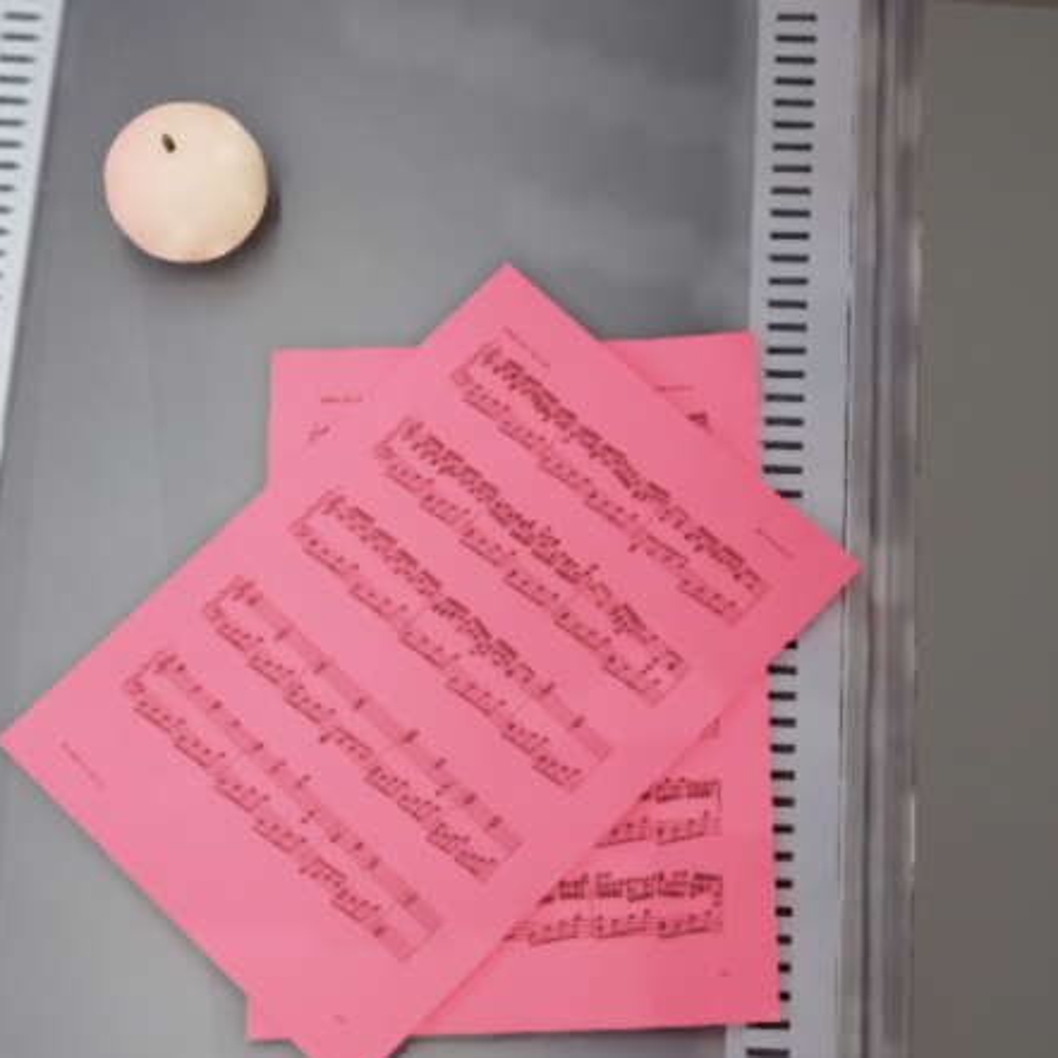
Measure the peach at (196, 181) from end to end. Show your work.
Physical size ≈ 6.7 cm
Opposite edges: (105, 181), (265, 181)
Size in pixels = 265 - 105 = 160 px
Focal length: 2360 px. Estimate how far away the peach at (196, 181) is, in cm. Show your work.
Distance from the camera = focal length · physical size / size in pixels = 2360 · 6.7 / 160 = 98.8 cm
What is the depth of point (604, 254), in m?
1.045
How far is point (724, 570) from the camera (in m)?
0.984
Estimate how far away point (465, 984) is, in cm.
93.5
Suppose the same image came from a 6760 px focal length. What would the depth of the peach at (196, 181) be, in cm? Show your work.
Distance from the camera = focal length · physical size / size in pixels = 6760 · 6.7 / 160 = 283.1 cm
